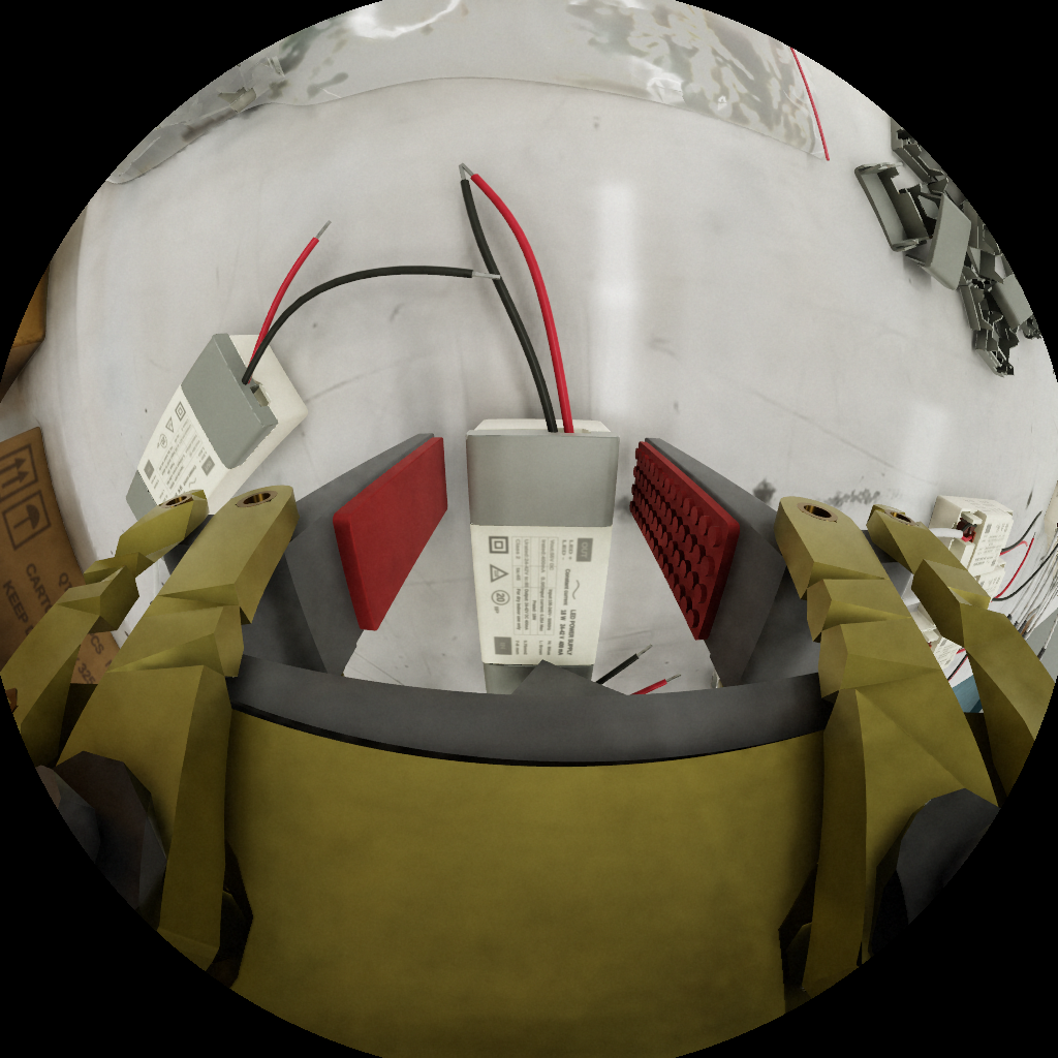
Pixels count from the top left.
The true width of the gray clip-on cover near (573,474) is 1.0 inches.
End to end, the gray clip-on cover near (573,474) spans about 1.5 inches.
The gray clip-on cover near (573,474) is at a depth of 3.7 inches.
